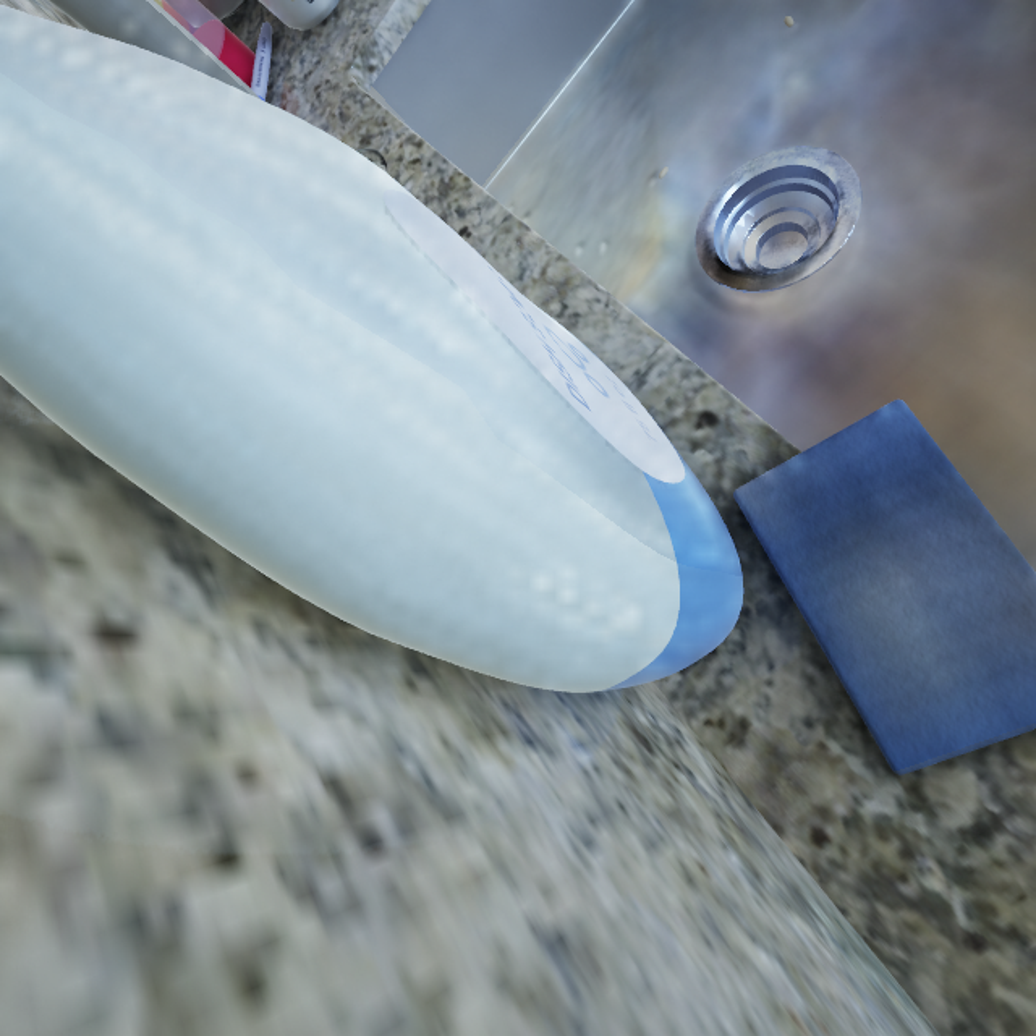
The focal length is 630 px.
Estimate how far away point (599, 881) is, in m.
0.136
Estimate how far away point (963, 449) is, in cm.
37.1
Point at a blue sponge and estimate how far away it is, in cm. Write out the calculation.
Pixel: (921, 664)
Edges: (828, 437), (1003, 739)
Size in pixels = √((1003 - 828)² + (739 - 437)²) = 349 px
Actual size ≈ 11.1 cm
Depth = focal length × actual size / size in pixels = 630 × 11.1 / 349 = 20.0 cm
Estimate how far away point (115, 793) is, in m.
0.079
